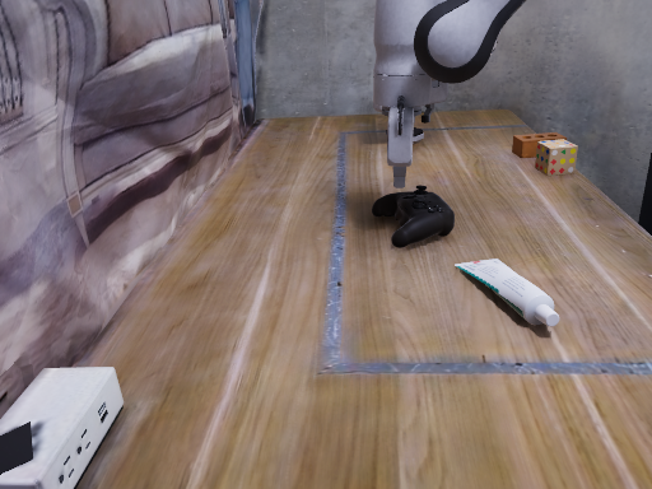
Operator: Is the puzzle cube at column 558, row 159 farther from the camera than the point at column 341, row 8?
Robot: no
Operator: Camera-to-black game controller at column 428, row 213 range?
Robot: Looks like 866 mm.
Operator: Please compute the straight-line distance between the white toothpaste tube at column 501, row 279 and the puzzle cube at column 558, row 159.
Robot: My estimate is 517 mm.
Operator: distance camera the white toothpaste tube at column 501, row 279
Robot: It's 703 mm away.
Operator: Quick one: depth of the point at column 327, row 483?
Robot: It's roughly 463 mm from the lens.
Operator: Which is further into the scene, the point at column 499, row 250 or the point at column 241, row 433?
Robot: The point at column 499, row 250 is further away.
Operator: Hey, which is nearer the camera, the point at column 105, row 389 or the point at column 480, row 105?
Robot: The point at column 105, row 389 is nearer the lens.
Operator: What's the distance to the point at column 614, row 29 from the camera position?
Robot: It's roughly 1604 mm from the lens.
